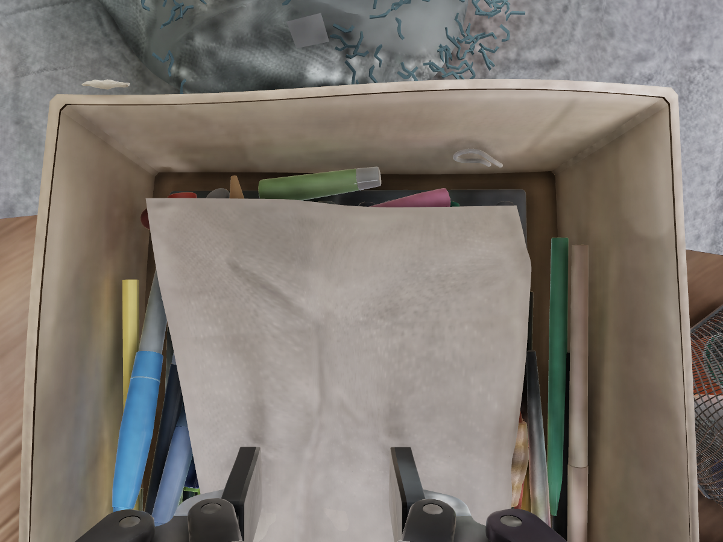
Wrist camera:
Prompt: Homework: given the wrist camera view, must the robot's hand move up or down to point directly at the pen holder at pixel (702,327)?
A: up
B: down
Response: A

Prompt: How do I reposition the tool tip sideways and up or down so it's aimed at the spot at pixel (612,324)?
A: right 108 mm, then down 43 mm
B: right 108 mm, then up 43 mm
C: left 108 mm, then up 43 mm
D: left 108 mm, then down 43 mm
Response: B

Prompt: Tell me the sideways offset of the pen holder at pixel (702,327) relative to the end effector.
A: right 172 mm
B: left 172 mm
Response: A

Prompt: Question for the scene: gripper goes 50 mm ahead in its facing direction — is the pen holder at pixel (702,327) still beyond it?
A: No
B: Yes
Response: B

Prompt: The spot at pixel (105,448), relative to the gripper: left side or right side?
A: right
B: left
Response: B

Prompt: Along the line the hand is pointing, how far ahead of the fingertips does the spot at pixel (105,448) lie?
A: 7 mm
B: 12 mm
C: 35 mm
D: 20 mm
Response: C

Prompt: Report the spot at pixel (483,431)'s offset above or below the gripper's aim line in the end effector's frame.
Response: Up 8 mm.

